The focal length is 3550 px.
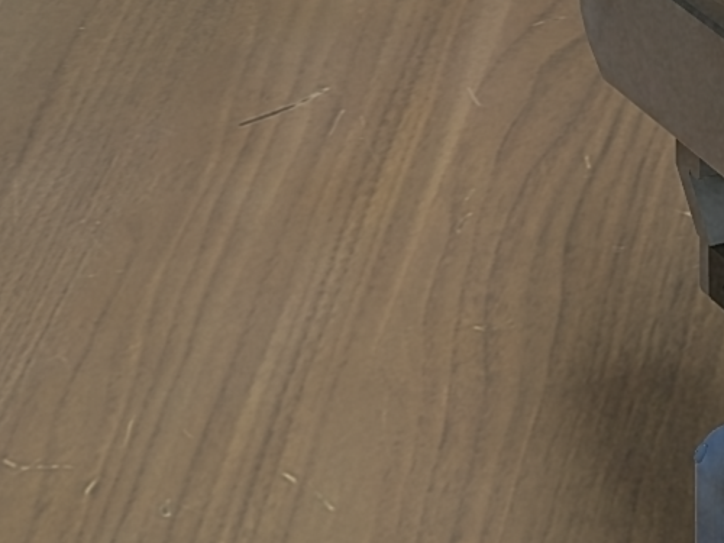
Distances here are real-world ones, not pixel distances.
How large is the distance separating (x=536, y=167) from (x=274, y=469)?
0.626ft

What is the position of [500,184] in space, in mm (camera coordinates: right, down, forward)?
(43, -27, 1101)

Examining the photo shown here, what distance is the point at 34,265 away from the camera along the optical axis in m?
1.065

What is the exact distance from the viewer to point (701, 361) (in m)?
1.002

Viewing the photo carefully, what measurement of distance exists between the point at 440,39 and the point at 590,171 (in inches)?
4.30

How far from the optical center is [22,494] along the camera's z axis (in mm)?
953

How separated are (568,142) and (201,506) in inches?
9.21

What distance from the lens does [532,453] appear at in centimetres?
96.2

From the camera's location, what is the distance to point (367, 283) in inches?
41.29

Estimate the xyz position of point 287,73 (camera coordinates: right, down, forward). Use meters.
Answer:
(-0.025, -0.066, 1.176)

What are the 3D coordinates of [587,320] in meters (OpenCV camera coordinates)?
(0.065, 0.014, 1.025)

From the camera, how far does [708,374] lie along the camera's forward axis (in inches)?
39.20

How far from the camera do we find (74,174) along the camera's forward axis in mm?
1116

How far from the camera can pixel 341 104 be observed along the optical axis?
115.4 cm

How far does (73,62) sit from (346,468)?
0.276 m

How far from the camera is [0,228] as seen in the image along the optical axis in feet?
3.565

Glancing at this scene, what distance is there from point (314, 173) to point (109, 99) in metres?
0.088
